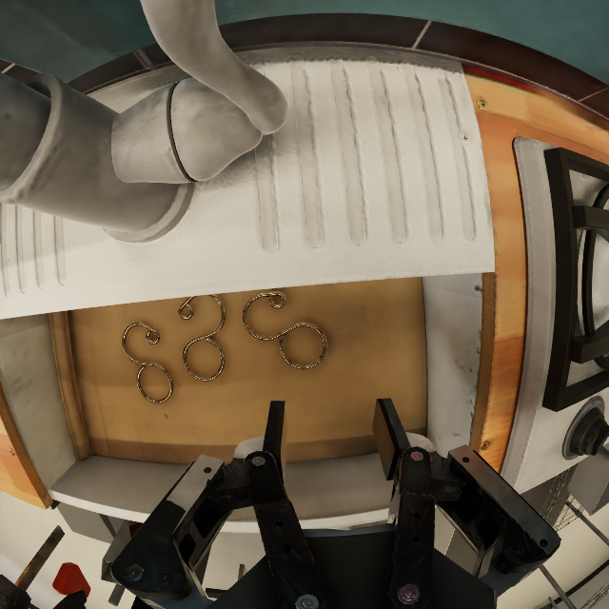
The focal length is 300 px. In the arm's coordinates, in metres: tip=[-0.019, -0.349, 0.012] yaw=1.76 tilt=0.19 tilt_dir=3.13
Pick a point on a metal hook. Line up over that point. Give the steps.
Metal hook: pixel (201, 378)
Where the gripper would land: (318, 363)
Offset right in the picture ≈ -0.091 m
Offset up in the picture ≈ -0.013 m
Picture right, in the arm's axes = (cos(yaw), sin(yaw)) = (cos(1.76), sin(1.76)) = (-0.188, 0.982)
Picture up, in the arm's axes = (-sin(yaw), cos(yaw)) = (-0.982, -0.188)
Move = offset right · picture right + offset up · picture up = -0.091 · (-0.188, 0.982) + (-0.013) · (-0.982, -0.188) = (0.030, -0.087) m
New position = tip + move = (-0.019, -0.349) + (0.030, -0.087) = (0.011, -0.436) m
Distance to move = √(0.030² + (-0.087)²) = 0.092 m
Lined up already (within 0.02 m)? 0.092 ≥ 0.02, so no
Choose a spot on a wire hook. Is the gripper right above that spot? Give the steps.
Wire hook: pixel (324, 337)
Where the gripper would land: (318, 363)
Offset right in the picture ≈ 0.004 m
Offset up in the picture ≈ 0.021 m
Picture right, in the arm's axes = (cos(yaw), sin(yaw)) = (cos(1.76), sin(1.76)) = (-0.188, 0.982)
Picture up, in the arm's axes = (-sin(yaw), cos(yaw)) = (-0.982, -0.188)
Move = offset right · picture right + offset up · picture up = 0.004 · (-0.188, 0.982) + 0.021 · (-0.982, -0.188) = (-0.021, 0.000) m
New position = tip + move = (-0.019, -0.349) + (-0.021, 0.000) = (-0.040, -0.349) m
Distance to move = √((-0.021)² + 0.000²) = 0.021 m
Lined up (within 0.02 m)? 0.021 ≥ 0.02, so no
